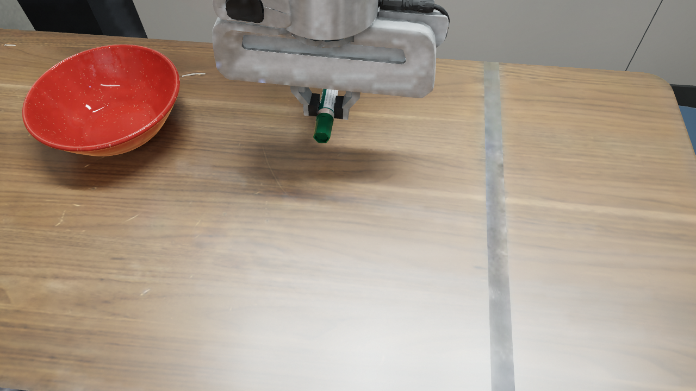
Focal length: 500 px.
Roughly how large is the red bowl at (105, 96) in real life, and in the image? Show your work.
True span ~ 16.5 cm
Edges: (24, 100), (176, 100)
Span in pixels = 176 - 24 = 152 px
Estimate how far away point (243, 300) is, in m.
0.459
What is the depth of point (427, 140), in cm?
56.9
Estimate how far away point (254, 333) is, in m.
0.441
